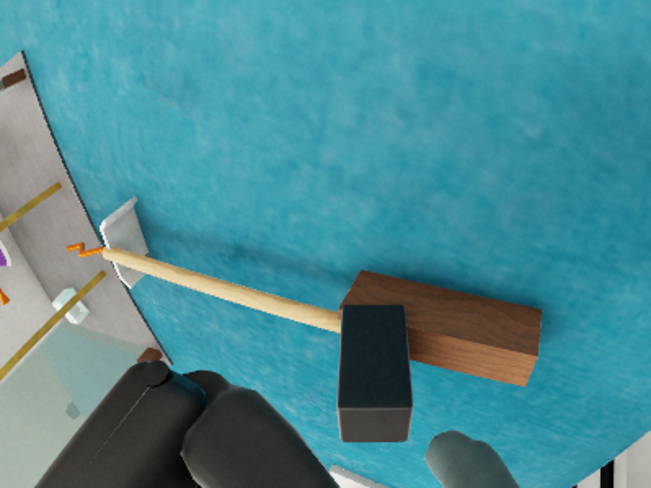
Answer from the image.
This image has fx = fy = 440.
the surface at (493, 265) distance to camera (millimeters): 184
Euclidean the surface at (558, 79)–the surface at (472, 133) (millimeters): 39
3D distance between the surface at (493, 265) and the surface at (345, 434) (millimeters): 96
